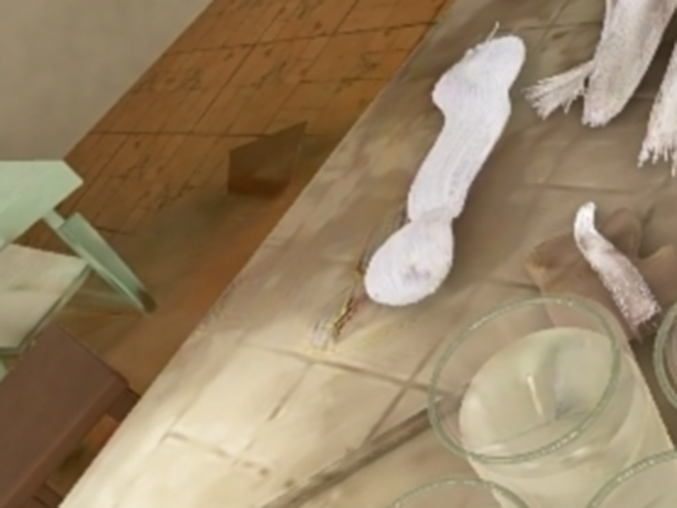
From where the picture was taken, pixel (624, 250) is about 54 cm away.
Straight-line distance, pixel (358, 460) to pixel (551, 272): 17 cm.
Pixel (514, 428) and pixel (624, 250) are 22 cm apart.
In this image, the depth of pixel (551, 272) is roughly 56 cm.
Pixel (639, 238) and pixel (282, 506) sit about 28 cm from each other.
In this image, the depth of pixel (514, 428) is roughly 36 cm.
